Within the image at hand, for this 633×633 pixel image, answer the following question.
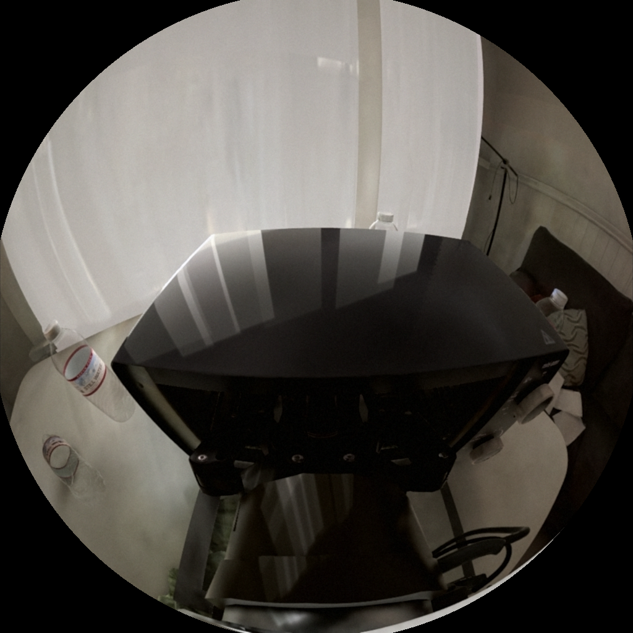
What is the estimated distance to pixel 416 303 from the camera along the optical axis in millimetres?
140

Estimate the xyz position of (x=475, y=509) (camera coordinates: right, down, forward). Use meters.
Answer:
(0.204, 0.248, 0.159)

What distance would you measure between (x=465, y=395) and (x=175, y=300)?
262 mm

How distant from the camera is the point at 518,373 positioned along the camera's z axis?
115 millimetres

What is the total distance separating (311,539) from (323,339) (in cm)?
9.2

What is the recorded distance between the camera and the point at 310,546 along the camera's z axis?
3.4 cm

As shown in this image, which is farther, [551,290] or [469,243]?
[551,290]

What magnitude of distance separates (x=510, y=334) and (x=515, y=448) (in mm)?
276

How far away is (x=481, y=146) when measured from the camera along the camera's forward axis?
2.668ft

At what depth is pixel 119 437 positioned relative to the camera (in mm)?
221

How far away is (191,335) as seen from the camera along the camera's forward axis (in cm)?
11.8

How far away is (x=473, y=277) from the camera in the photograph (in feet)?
0.557

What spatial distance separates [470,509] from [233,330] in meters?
0.343

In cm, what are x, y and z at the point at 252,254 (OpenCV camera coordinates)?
(-5.9, -5.6, 19.4)

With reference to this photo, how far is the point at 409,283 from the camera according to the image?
158 millimetres

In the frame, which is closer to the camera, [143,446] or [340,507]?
[340,507]

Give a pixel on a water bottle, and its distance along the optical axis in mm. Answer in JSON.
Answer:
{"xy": [70, 365], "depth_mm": 150}
